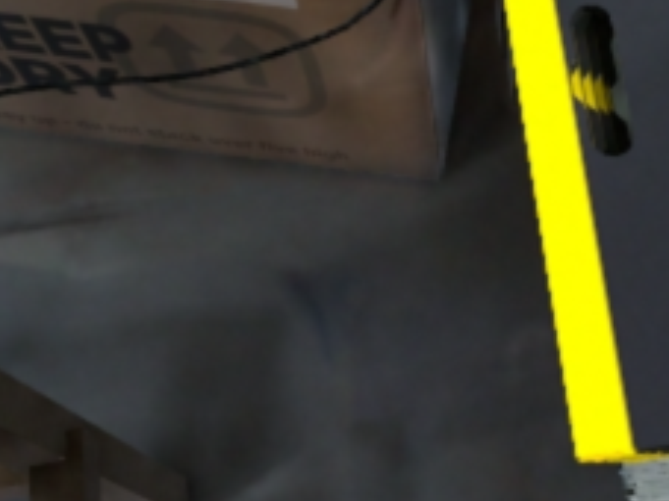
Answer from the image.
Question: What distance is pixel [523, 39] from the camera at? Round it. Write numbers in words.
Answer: Nineteen centimetres.

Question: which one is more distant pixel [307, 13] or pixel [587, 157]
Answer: Pixel [307, 13].

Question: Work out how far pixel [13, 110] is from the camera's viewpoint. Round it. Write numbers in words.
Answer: One hundred thirteen centimetres.

